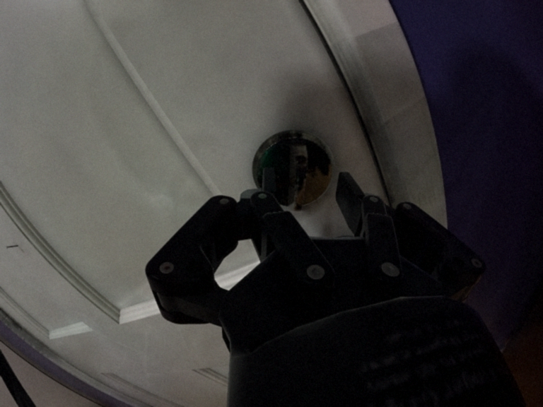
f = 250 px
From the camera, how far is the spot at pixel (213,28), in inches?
5.4 inches

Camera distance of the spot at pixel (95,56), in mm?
149 millimeters

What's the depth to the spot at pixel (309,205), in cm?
21.0 centimeters

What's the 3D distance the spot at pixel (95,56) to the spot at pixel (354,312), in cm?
23.9 centimeters

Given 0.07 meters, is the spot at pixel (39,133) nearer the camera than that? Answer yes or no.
No

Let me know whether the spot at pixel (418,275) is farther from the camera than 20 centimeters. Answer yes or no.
No

